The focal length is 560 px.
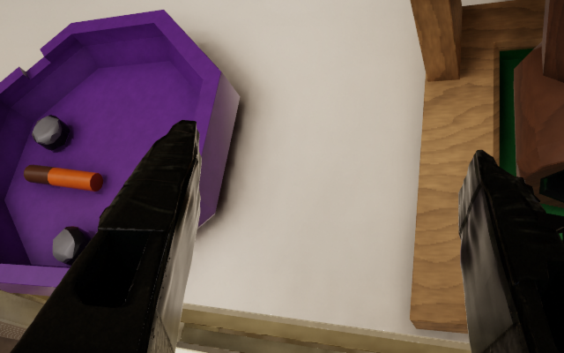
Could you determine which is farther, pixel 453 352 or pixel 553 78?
pixel 453 352

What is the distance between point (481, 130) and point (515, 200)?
113 mm

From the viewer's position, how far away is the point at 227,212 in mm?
241

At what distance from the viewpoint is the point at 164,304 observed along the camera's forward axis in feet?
0.262

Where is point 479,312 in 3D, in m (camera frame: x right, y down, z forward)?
(0.033, 0.022, 0.091)

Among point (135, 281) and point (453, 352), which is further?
point (453, 352)

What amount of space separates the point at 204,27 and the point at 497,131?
0.544 ft

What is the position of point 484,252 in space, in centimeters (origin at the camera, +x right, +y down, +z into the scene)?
(3.4, 1.3, 9.2)

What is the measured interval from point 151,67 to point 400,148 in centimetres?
13.9

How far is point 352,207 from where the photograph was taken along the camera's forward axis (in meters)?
0.221

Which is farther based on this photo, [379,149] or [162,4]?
[162,4]

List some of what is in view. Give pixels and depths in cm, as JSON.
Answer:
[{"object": "cigarette butt", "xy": [91, 184], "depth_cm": 25.7}]

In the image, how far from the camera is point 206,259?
9.23 inches

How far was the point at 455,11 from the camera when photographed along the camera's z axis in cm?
19.4

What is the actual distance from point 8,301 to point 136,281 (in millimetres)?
291

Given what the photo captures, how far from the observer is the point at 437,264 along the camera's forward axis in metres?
0.185

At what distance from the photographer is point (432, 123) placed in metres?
0.208

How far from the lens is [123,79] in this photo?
29.1cm
